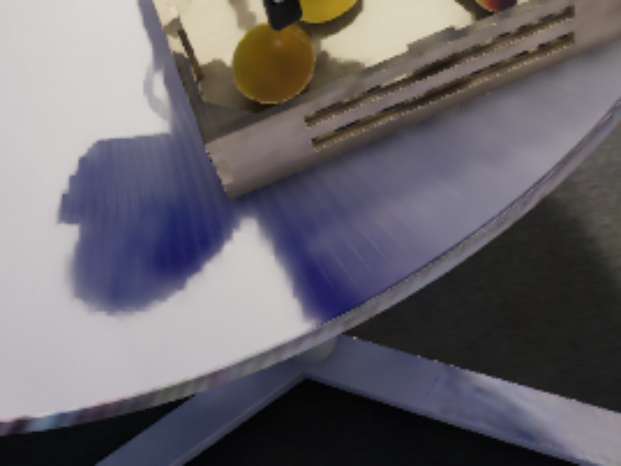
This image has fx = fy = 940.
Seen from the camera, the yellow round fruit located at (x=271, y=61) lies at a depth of 61.3 centimetres.
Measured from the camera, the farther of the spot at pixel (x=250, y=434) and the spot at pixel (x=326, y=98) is the spot at pixel (x=250, y=434).
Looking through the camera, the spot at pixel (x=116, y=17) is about 77.5 centimetres away.
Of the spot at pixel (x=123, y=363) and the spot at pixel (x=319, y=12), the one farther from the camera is the spot at pixel (x=319, y=12).
